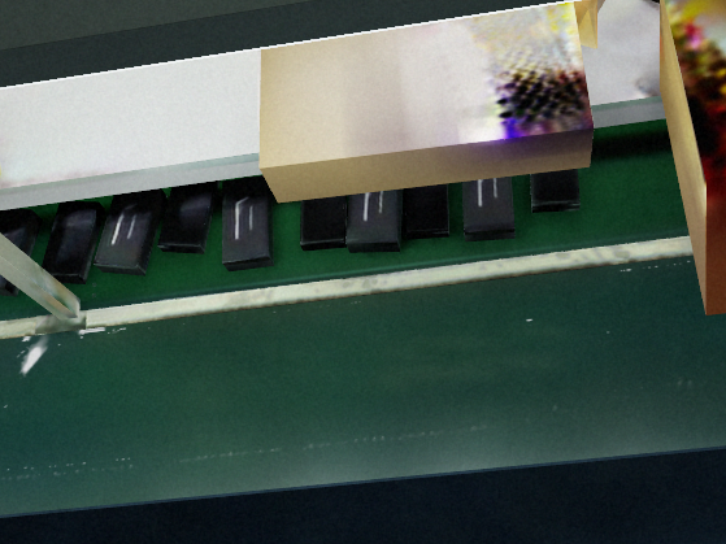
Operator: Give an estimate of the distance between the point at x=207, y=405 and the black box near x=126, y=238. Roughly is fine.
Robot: Approx. 0.4m.
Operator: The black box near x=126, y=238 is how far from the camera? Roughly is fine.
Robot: Approx. 1.7m.
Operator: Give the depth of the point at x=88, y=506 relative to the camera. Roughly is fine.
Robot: Approx. 1.6m.
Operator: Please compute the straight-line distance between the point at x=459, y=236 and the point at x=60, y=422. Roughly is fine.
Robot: Approx. 0.8m.
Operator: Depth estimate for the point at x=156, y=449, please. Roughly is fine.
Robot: Approx. 1.6m.
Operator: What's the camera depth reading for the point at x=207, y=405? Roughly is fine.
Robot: Approx. 1.6m.
